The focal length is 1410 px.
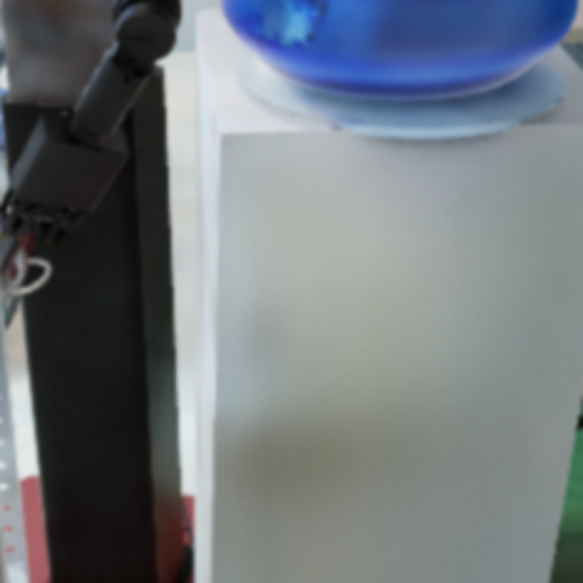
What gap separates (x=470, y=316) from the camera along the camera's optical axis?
3.607 ft

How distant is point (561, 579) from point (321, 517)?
3.351 ft

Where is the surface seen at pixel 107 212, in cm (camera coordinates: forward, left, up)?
(161.5, 21.1, 9.2)

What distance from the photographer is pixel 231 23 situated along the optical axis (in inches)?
41.36

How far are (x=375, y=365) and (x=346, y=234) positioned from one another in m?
0.12

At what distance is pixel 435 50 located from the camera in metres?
0.98

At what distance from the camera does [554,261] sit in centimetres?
108.6

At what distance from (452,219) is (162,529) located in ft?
3.08

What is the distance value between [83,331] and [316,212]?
715 millimetres

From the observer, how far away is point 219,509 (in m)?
1.16

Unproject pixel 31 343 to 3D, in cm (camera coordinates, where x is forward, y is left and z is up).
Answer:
(172.0, 32.2, -6.4)

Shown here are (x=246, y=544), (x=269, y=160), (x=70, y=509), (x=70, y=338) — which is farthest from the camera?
(x=70, y=509)

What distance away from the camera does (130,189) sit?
1.60 metres

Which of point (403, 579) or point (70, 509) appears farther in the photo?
point (70, 509)

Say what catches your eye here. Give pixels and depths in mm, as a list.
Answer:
- water dispenser (452,348): 1111 mm

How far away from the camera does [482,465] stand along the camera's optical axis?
1.17 m

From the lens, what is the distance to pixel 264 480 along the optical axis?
114.7 cm

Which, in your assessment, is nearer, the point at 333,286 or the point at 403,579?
the point at 333,286
